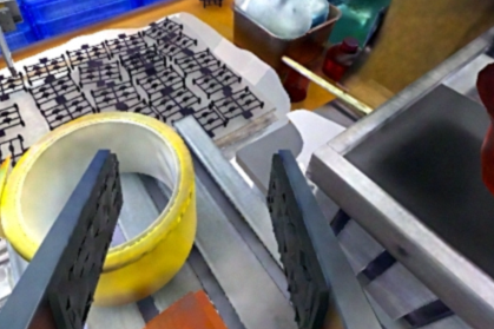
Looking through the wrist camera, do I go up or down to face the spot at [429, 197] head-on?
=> It has to go down to point at the spot at [429, 197].
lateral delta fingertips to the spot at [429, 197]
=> Approximately 114 mm to the right.
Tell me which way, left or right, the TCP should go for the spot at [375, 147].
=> Looks like right.
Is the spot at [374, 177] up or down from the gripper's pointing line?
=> In the tool frame, pointing straight at the spot at [374, 177] requires the gripper to move down.
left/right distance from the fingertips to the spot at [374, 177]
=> 92 mm to the right, roughly.
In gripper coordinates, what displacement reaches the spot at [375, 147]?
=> Measured from the fingertips in the tool frame, the spot at [375, 147] lies 99 mm to the right, 26 mm down and 60 mm forward.
